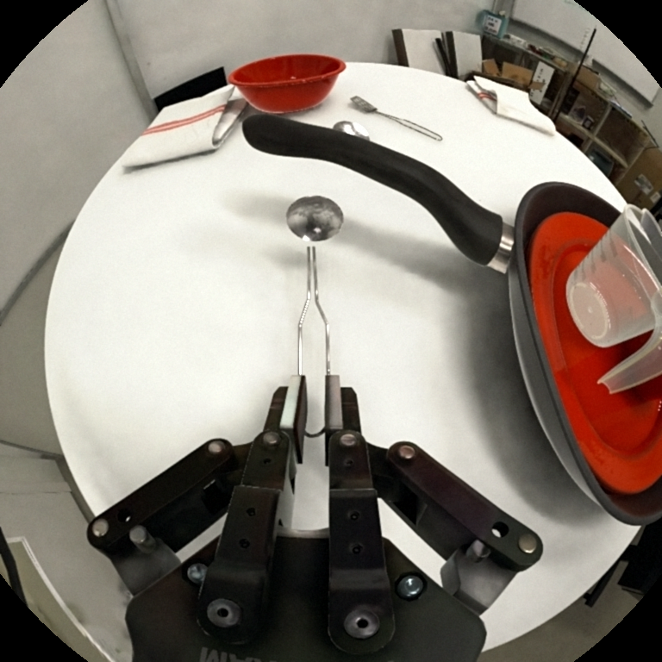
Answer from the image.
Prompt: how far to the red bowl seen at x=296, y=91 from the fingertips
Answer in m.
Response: 0.350

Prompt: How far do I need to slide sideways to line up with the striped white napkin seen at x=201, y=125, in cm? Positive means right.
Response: -16.2

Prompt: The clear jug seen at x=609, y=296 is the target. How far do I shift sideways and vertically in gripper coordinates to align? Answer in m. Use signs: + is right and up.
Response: [0.183, 0.053]

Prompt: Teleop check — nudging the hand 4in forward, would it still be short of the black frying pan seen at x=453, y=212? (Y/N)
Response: N

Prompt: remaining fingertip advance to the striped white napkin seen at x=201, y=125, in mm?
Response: 255

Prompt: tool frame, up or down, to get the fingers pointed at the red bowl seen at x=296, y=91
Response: up

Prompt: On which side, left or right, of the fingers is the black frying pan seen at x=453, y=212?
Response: right

